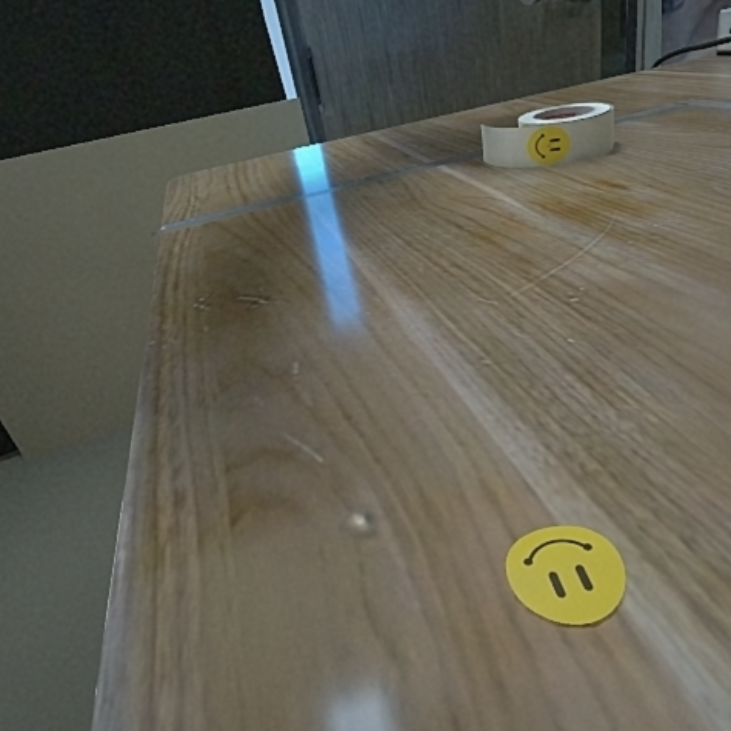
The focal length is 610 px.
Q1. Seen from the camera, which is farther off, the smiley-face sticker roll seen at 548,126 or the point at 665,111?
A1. point at 665,111

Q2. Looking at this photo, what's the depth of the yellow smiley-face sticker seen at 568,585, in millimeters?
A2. 125

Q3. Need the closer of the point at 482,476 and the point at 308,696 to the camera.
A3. point at 308,696

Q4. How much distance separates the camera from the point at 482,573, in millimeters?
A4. 134

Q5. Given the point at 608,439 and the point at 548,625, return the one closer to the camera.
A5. point at 548,625

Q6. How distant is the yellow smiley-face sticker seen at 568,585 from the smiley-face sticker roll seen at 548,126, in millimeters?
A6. 362

